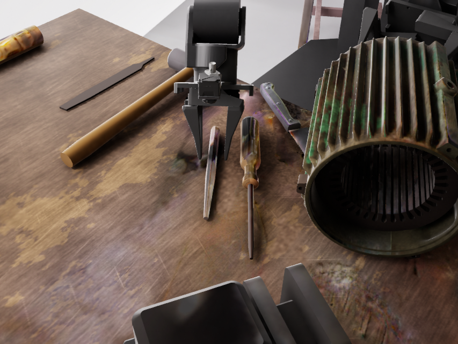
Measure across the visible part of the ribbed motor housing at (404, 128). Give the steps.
True size ~ 25.9 cm
Opposite edges: (388, 257), (416, 40)
Size in the image = sqrt((416 - 388)**2 + (257 - 40)**2) = 219 px
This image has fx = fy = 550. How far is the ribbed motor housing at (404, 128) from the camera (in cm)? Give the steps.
Depth = focal length * true size / size in the image = 550 * 25.9 / 219 = 65.0 cm
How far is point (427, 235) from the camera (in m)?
0.628
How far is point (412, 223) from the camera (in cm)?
63.1
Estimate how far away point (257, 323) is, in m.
0.453
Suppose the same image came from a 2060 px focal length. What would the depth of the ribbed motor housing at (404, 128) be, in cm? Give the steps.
Depth = focal length * true size / size in the image = 2060 * 25.9 / 219 = 243.6 cm
